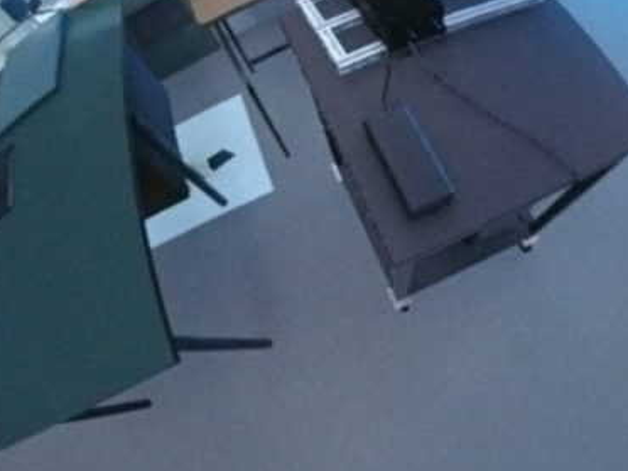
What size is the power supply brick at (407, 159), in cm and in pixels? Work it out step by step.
Real size ≈ 14.1 cm
Endpoints: (383, 111), (434, 212)
Size in the image = √((434 - 383)² + (212 - 111)²) = 113 px
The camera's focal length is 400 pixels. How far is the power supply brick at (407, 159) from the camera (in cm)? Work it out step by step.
Depth = focal length · real size / size in the image = 400 · 14.1 / 113 = 49.9 cm
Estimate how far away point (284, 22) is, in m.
0.593
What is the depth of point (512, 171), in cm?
48.7
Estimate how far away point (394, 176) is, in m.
0.459
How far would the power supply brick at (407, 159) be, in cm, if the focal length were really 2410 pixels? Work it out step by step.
Depth = focal length · real size / size in the image = 2410 · 14.1 / 113 = 300.7 cm
